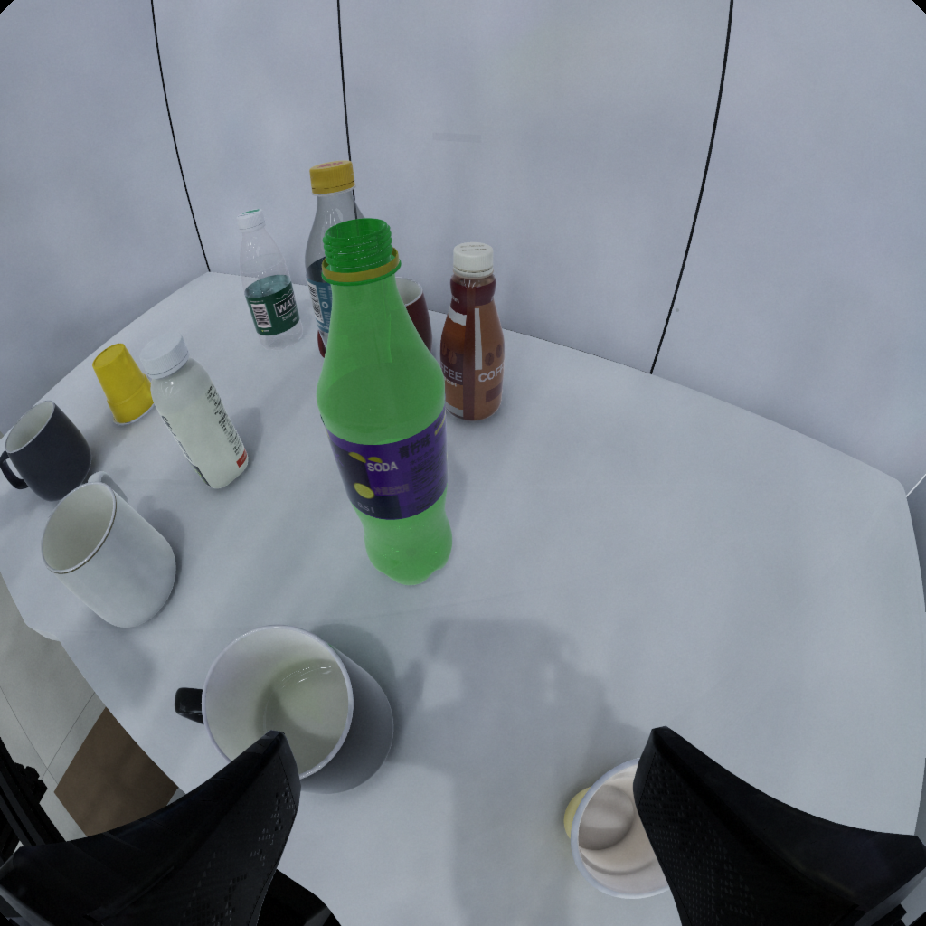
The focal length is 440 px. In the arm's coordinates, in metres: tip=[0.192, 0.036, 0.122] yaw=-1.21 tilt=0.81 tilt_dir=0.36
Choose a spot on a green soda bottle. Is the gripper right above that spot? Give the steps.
Green soda bottle: pixel (368, 346)
Where the gripper would land: (466, 777)
Offset right in the picture: about -0.038 m
Offset up in the picture: about 0.145 m
Picture right, in the arm's axes = (cos(yaw), sin(yaw)) = (cos(-1.21), sin(-1.21)) = (0.353, -0.936)
Picture up, in the arm's axes = (-sin(yaw), cos(yaw)) = (0.936, 0.353)
Move = offset right * picture right + offset up * picture up = -0.038 * (0.353, -0.936) + 0.145 * (0.936, 0.353) = (0.122, 0.087) m
Target = tip + move = (0.192, 0.036) + (0.122, 0.087) = (0.314, 0.123) m
Length of the move = sqrt(0.122^2 + 0.087^2) = 0.150 m
Lined up (within 0.02 m)? 0.150 >= 0.02, so no
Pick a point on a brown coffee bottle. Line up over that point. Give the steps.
Brown coffee bottle: pixel (480, 395)
Where the gripper would land: (466, 777)
Offset right in the picture: about 0.015 m
Offset up in the picture: about 0.303 m
Picture right, in the arm's axes = (cos(yaw), sin(yaw)) = (cos(-1.21), sin(-1.21)) = (0.353, -0.936)
Picture up, in the arm's axes = (-sin(yaw), cos(yaw)) = (0.936, 0.353)
Move = offset right * picture right + offset up * picture up = 0.015 * (0.353, -0.936) + 0.303 * (0.936, 0.353) = (0.289, 0.093) m
Target = tip + move = (0.192, 0.036) + (0.289, 0.093) = (0.481, 0.129) m
Length of the move = sqrt(0.289^2 + 0.093^2) = 0.304 m
Lined up before the move (within 0.02 m)? 0.304 >= 0.02, so no
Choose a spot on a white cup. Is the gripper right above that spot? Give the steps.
White cup: pixel (92, 519)
Where the gripper would land: (466, 777)
Offset right in the picture: about -0.317 m
Offset up in the picture: about 0.148 m
Picture right, in the arm's axes = (cos(yaw), sin(yaw)) = (cos(-1.21), sin(-1.21)) = (0.353, -0.936)
Picture up, in the arm's axes = (-sin(yaw), cos(yaw)) = (0.936, 0.353)
Move = offset right * picture right + offset up * picture up = -0.317 * (0.353, -0.936) + 0.148 * (0.936, 0.353) = (0.027, 0.349) m
Target = tip + move = (0.192, 0.036) + (0.027, 0.349) = (0.219, 0.385) m
Length of the move = sqrt(0.027^2 + 0.349^2) = 0.350 m
Lined up (within 0.02 m)? 0.350 >= 0.02, so no
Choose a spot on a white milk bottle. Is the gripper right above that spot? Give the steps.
White milk bottle: pixel (211, 428)
Where the gripper would land: (466, 777)
Offset right in the picture: about -0.211 m
Offset up in the picture: about 0.236 m
Picture right, in the arm's axes = (cos(yaw), sin(yaw)) = (cos(-1.21), sin(-1.21)) = (0.353, -0.936)
Picture up, in the arm's axes = (-sin(yaw), cos(yaw)) = (0.936, 0.353)
Move = offset right * picture right + offset up * picture up = -0.211 * (0.353, -0.936) + 0.236 * (0.936, 0.353) = (0.146, 0.281) m
Target = tip + move = (0.192, 0.036) + (0.146, 0.281) = (0.338, 0.317) m
Length of the move = sqrt(0.146^2 + 0.281^2) = 0.317 m
Lined up (within 0.02 m)? 0.317 >= 0.02, so no
